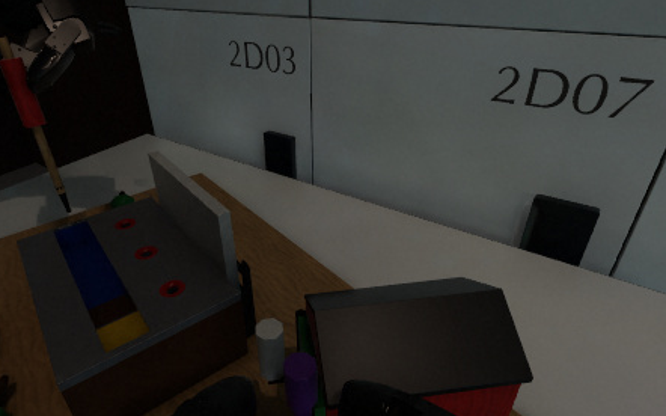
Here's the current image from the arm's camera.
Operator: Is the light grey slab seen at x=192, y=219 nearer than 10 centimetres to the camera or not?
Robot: no
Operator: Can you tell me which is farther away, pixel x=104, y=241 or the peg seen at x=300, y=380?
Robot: pixel x=104, y=241
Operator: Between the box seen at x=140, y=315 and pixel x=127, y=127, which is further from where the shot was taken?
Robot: pixel x=127, y=127
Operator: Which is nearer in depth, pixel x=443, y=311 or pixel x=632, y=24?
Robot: pixel x=443, y=311
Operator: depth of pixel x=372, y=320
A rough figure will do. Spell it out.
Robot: twenty centimetres
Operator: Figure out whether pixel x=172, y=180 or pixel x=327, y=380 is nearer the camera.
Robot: pixel x=327, y=380
